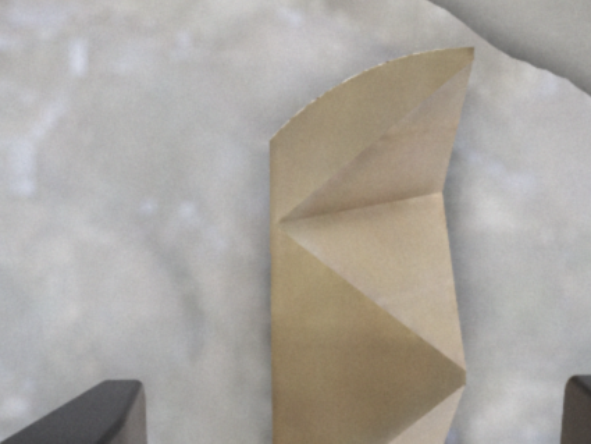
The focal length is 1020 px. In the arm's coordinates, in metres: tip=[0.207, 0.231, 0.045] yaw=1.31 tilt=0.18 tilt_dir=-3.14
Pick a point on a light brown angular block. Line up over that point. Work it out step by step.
Light brown angular block: at (377, 329)
Spot straight below the gripper: (351, 402)
Gap right in the picture: about 0.003 m
Gap up in the picture: about 0.009 m
Picture right, in the arm's axes = (cos(yaw), sin(yaw)) = (cos(1.31), sin(1.31)) = (0.258, 0.966)
Picture up, in the arm's axes = (-sin(yaw), cos(yaw)) = (-0.966, 0.258)
Move = gap right * picture right + gap up * picture up = 0.003 * (0.258, 0.966) + 0.009 * (-0.966, 0.258) = (-0.008, 0.005) m
New position = tip + move = (0.207, 0.231) + (-0.008, 0.005) = (0.199, 0.236) m
Length of the move = sqrt((-0.008)^2 + 0.005^2) = 0.009 m
Already lined up (within 0.02 m)? 0.009 < 0.02, so yes
